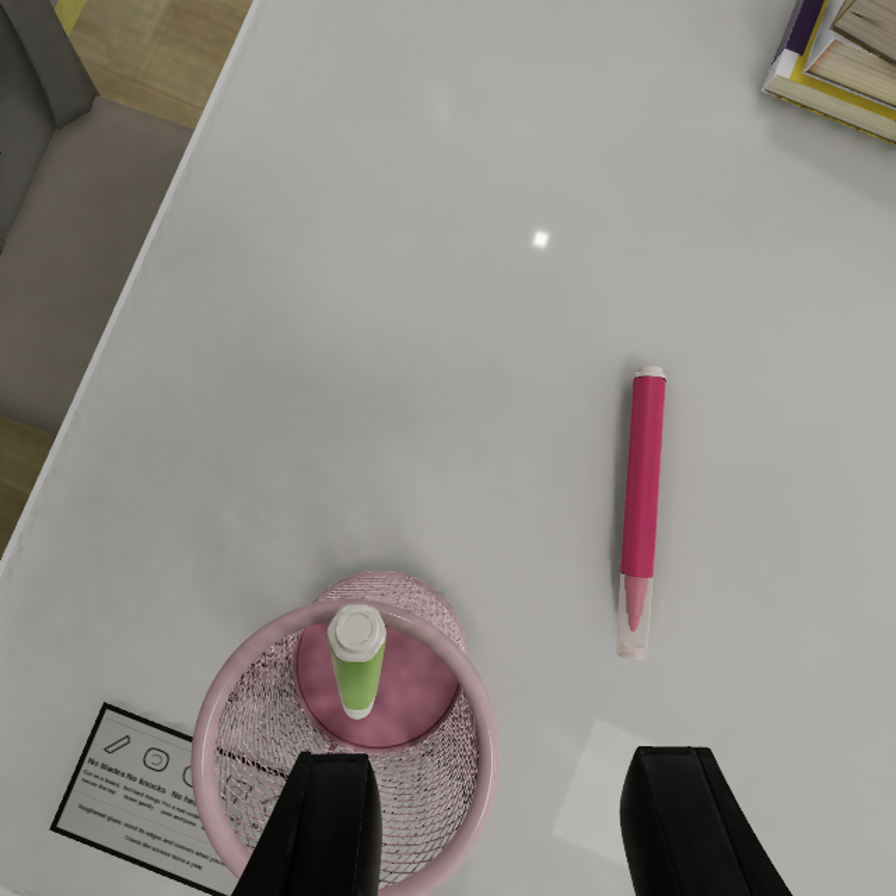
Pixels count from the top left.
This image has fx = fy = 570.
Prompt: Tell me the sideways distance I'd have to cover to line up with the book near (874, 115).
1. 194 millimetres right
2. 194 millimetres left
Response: 1. 194 millimetres right

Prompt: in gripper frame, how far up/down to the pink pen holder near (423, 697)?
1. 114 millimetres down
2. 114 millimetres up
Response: 1. 114 millimetres down

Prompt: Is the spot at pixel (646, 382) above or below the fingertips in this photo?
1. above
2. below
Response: 1. above

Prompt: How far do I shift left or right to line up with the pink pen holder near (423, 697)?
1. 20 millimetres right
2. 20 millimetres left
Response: 2. 20 millimetres left

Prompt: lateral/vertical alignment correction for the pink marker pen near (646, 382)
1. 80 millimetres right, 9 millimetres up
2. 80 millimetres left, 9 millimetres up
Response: 1. 80 millimetres right, 9 millimetres up

